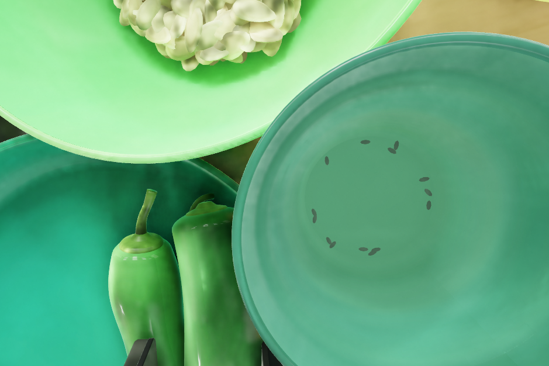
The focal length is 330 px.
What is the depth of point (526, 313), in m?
0.075
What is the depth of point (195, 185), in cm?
14.0
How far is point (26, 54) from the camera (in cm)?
11.5
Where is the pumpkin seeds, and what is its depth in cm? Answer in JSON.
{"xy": [199, 42], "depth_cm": 13.0}
